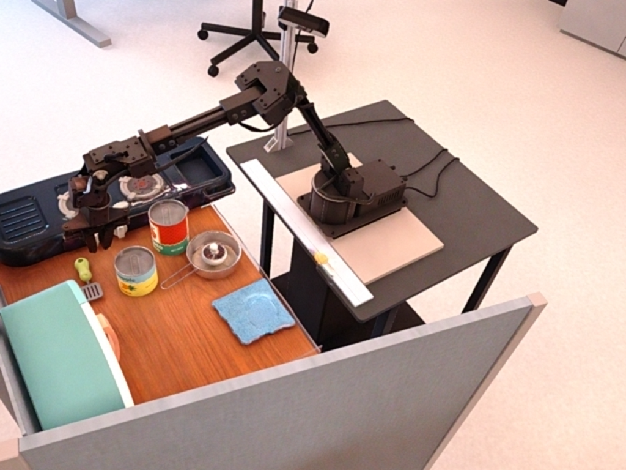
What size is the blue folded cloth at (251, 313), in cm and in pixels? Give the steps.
Actual size ~ 9.6 cm
Opposite edges: (229, 324), (279, 301)
Size in the image = sqrt((279 - 229)**2 + (324 - 301)**2) = 55 px
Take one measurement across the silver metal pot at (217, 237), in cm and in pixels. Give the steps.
Actual size ~ 7.9 cm
Opposite edges: (195, 236), (203, 277)
Size in the image = sqrt((203 - 195)**2 + (277 - 236)**2) = 42 px
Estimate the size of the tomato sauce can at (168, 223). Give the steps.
Actual size ~ 10.2 cm
Opposite edges: (168, 199), (168, 255)
Size in the image = 255 - 199 = 56 px
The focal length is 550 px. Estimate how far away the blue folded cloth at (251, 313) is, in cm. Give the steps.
Distance = focal length * actual size / size in the image = 550 * 9.6 / 55 = 96.0 cm
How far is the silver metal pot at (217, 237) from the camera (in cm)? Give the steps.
Distance = focal length * actual size / size in the image = 550 * 7.9 / 42 = 103.5 cm
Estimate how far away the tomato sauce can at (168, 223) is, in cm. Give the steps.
Distance = focal length * actual size / size in the image = 550 * 10.2 / 56 = 100.2 cm
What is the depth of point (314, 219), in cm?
107.1
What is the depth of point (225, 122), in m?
0.79
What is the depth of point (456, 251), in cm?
109.8
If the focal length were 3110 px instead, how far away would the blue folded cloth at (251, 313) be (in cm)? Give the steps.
Distance = focal length * actual size / size in the image = 3110 * 9.6 / 55 = 542.8 cm
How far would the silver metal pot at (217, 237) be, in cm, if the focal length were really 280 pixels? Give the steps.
Distance = focal length * actual size / size in the image = 280 * 7.9 / 42 = 52.7 cm
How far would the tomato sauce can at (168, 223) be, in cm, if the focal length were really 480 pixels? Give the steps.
Distance = focal length * actual size / size in the image = 480 * 10.2 / 56 = 87.4 cm
